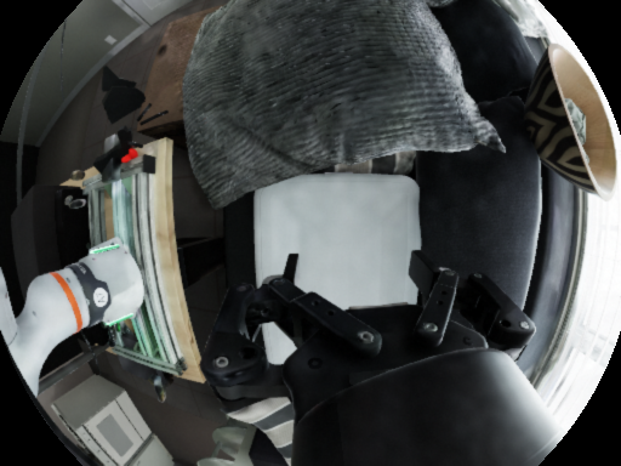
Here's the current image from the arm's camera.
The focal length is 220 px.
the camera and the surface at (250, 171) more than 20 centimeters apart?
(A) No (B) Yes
B
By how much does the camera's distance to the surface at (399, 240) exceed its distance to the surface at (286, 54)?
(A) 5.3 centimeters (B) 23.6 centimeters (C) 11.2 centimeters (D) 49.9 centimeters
B
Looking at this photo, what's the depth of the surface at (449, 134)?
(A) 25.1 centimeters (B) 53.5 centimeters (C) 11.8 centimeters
A
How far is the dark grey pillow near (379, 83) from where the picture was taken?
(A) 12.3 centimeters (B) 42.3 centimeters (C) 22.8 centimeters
C
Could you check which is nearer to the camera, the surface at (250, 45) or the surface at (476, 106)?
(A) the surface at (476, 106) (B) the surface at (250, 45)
A
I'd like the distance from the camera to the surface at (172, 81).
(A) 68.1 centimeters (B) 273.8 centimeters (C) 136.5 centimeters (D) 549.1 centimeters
A
